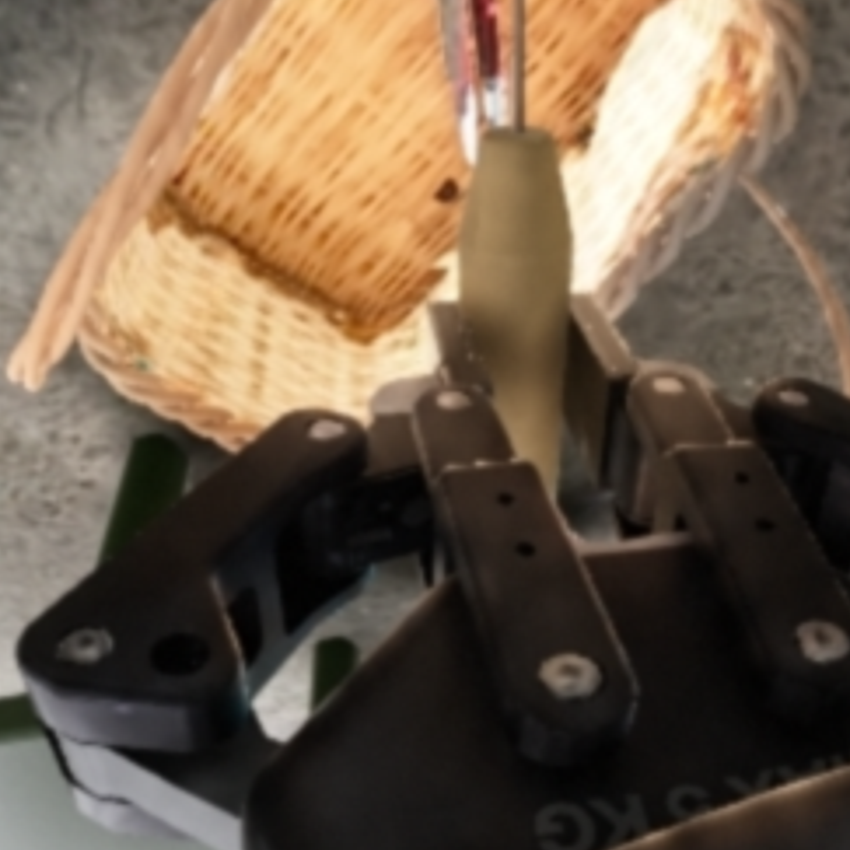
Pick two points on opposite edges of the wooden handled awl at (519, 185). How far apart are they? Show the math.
Actual span: about 1.6 cm
Edges: (468, 185), (563, 185)
Apparent span = 563 - 468 = 95 px
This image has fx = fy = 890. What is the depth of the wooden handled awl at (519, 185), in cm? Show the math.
Depth = focal length * actual span / apparent span = 890 * 1.6 / 95 = 15.0 cm
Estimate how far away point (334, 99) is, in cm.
34.9
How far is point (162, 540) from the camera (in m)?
0.097
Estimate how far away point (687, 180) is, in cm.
25.8
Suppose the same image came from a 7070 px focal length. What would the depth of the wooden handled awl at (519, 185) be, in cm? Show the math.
Depth = focal length * actual span / apparent span = 7070 * 1.6 / 95 = 119.1 cm
